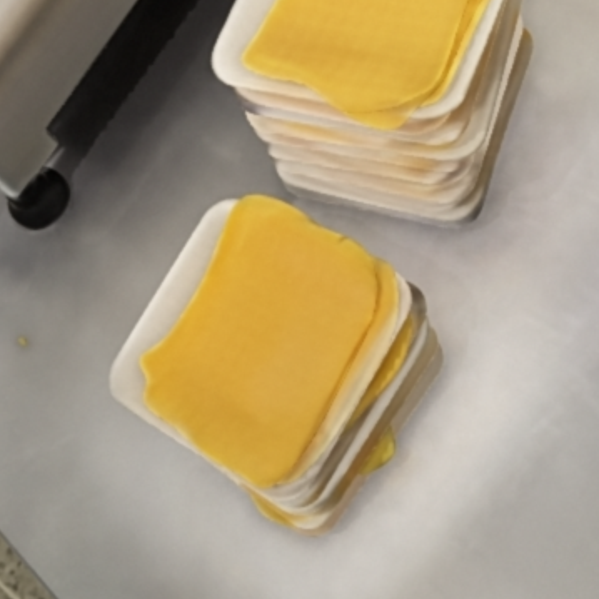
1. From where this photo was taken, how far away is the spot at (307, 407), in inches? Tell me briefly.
21.9 in.
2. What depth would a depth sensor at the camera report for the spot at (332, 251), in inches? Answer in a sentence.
I'd say 22.5 in.
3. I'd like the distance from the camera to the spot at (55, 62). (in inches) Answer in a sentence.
That's 26.4 in.
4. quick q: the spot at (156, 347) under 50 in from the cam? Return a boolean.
True
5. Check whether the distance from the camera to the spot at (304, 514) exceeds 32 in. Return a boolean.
False
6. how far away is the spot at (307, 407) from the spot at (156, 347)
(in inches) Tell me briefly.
Around 3.6 in, point to point.
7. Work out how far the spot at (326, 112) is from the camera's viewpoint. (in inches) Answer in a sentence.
The spot at (326, 112) sits about 21.9 in away.
